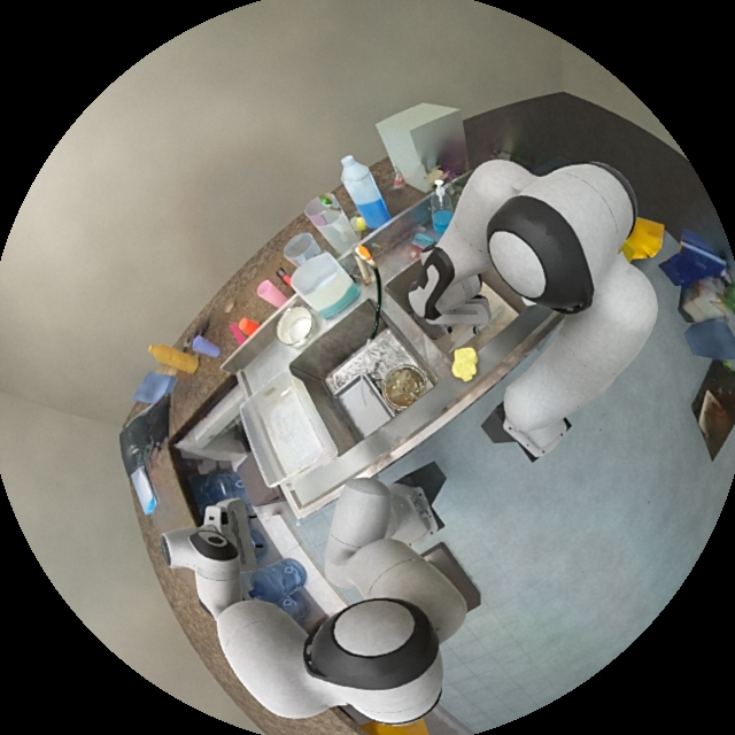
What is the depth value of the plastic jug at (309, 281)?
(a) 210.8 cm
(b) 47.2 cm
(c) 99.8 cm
c
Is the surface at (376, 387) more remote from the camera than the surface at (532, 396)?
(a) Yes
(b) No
a
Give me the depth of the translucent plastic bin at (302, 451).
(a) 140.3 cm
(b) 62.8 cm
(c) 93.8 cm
c
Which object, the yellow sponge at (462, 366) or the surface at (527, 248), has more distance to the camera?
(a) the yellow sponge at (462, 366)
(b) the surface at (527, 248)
a
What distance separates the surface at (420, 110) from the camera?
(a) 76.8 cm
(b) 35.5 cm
a
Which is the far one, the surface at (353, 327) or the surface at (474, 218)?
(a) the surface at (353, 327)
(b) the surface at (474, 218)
a
